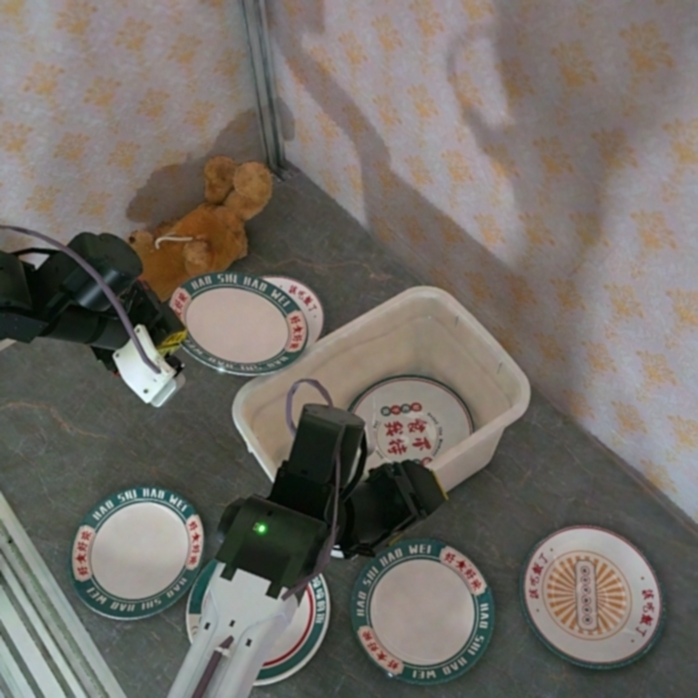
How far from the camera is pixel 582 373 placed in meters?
1.137

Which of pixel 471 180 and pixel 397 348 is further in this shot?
pixel 397 348

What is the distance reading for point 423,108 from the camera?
1087 mm

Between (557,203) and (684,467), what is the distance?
382mm

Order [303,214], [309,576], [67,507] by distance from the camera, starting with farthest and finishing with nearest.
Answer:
[303,214], [67,507], [309,576]

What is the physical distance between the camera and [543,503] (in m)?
1.145

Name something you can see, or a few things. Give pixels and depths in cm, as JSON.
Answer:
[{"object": "white plate", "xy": [444, 632], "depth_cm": 105.1}]

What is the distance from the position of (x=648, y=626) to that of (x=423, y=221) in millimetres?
633

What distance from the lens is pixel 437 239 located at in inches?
49.18

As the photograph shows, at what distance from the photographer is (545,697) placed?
101.4cm

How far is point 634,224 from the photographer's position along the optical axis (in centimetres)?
88.8

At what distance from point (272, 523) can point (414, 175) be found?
686 millimetres

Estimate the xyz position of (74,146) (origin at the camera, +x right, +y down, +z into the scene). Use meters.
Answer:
(-0.408, -0.301, 1.245)

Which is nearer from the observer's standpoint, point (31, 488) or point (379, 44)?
point (379, 44)

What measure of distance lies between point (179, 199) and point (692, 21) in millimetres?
972

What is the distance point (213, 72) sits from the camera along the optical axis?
132.3 centimetres

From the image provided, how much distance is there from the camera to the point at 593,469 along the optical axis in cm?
116.9

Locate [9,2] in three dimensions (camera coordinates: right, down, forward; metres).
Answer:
(-0.421, -0.430, 1.036)
